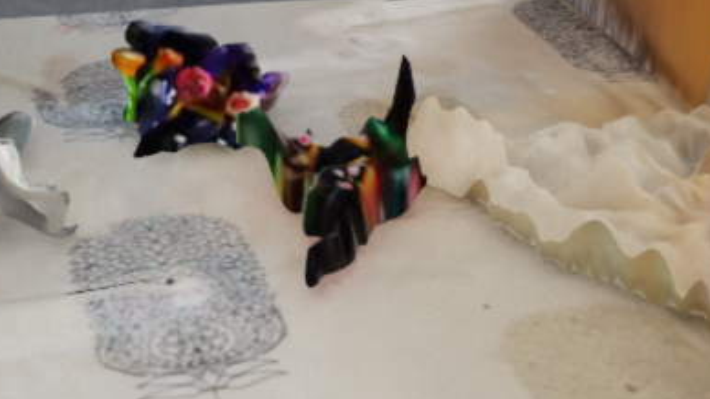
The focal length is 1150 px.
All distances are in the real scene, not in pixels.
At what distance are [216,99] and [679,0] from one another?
0.919ft

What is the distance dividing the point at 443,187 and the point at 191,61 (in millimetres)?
152

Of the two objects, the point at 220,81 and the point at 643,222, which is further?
the point at 220,81

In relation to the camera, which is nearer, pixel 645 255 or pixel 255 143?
pixel 645 255

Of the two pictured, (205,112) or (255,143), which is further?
(205,112)

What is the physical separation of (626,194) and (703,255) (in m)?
0.058

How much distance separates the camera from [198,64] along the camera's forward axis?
0.618 m

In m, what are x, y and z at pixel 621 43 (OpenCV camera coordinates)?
(0.173, -0.102, 0.753)

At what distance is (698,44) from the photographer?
0.668 m

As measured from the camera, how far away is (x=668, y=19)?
0.695 m

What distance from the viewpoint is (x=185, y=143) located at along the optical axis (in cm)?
61.8

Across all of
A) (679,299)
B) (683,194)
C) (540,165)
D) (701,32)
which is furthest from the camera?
(701,32)

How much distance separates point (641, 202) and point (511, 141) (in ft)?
0.332

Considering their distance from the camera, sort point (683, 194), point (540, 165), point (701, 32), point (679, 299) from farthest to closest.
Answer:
point (701, 32)
point (540, 165)
point (683, 194)
point (679, 299)

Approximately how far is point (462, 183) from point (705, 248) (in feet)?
0.435

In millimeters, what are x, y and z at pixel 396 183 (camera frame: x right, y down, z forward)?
(20, -8, 559)

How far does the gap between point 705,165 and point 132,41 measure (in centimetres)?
30.9

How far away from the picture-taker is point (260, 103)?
2.035 ft

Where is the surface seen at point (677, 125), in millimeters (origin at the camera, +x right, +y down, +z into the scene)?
(176, -40, 633)

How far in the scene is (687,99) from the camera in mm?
683

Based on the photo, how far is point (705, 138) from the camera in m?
0.623

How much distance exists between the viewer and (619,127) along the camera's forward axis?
0.623m

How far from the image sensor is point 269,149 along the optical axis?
1.827ft
